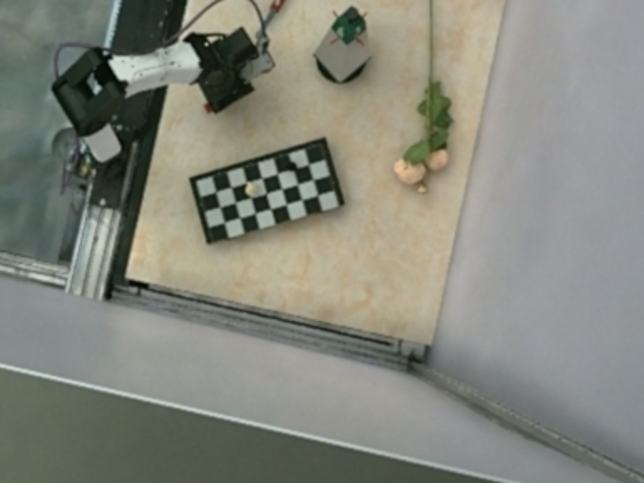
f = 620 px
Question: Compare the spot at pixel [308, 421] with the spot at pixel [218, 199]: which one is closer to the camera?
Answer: the spot at pixel [308, 421]

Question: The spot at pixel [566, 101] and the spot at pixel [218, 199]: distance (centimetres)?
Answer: 70 cm

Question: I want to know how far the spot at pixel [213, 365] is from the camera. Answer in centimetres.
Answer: 74 cm

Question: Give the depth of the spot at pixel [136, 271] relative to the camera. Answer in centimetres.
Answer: 138 cm

